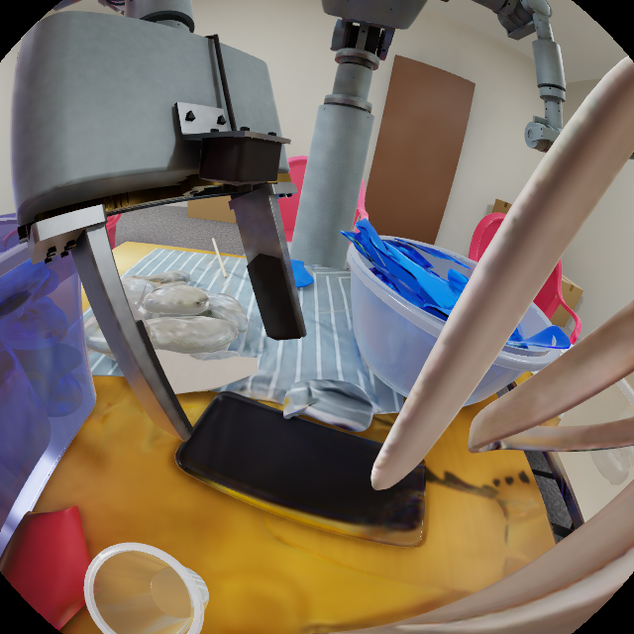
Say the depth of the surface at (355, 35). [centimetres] 47.0 cm.
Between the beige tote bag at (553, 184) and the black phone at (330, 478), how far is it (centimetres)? 18.2 cm.
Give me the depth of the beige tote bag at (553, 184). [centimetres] 3.0 cm.
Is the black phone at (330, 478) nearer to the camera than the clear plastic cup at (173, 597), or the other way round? The clear plastic cup.
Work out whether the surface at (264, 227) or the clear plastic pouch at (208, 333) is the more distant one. The clear plastic pouch at (208, 333).
